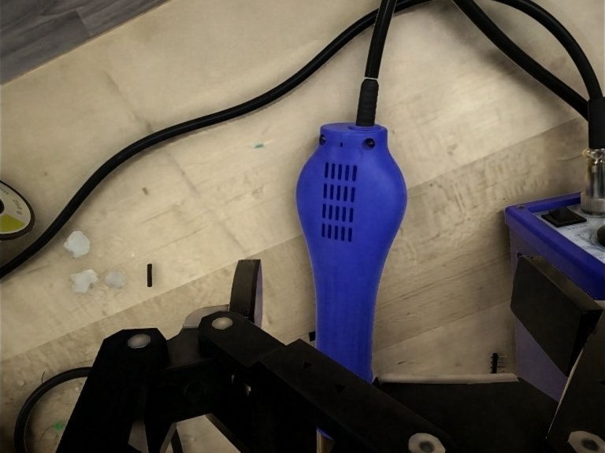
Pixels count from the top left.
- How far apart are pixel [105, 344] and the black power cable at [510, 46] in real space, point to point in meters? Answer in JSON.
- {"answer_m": 0.215}
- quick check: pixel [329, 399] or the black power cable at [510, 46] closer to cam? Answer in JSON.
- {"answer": "pixel [329, 399]"}
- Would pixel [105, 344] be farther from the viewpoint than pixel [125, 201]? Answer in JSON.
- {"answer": false}
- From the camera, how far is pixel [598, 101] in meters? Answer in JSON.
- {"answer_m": 0.218}
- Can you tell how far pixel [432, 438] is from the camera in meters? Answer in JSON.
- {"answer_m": 0.075}
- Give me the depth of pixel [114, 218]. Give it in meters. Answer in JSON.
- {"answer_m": 0.264}
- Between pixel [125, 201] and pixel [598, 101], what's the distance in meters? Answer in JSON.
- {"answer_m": 0.242}
